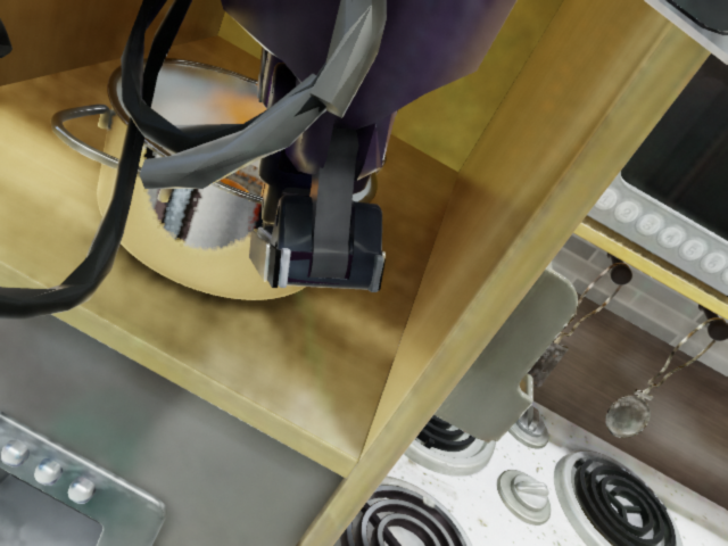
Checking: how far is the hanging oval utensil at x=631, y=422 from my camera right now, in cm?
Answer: around 58.2 cm
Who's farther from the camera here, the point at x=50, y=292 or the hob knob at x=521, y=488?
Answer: the hob knob at x=521, y=488
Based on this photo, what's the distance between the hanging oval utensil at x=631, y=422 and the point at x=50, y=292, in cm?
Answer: around 59.7 cm
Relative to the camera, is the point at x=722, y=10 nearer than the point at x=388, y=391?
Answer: yep
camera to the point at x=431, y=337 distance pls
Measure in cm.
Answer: around 23.4 cm
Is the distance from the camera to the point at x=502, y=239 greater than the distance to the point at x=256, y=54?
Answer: nope
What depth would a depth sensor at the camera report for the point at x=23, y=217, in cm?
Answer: around 26.1 cm
